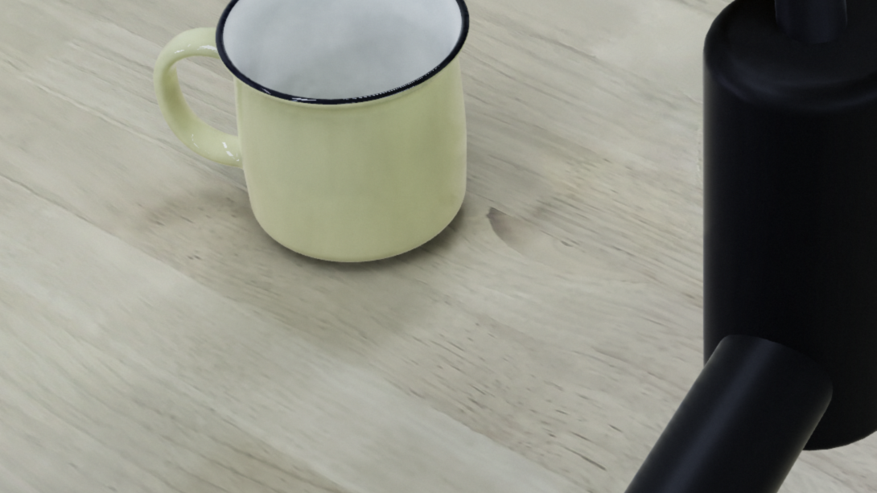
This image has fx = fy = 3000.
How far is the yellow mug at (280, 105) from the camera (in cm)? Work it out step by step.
Real size: about 12.4 cm
Edge pixels: (157, 103), (464, 110)
Apparent size = sqrt((464 - 157)^2 + (110 - 103)^2) = 307 px
Depth = focal length * real size / apparent size = 3000 * 12.4 / 307 = 121.2 cm
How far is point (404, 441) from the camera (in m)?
1.080
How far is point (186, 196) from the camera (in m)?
1.196
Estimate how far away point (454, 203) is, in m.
1.158
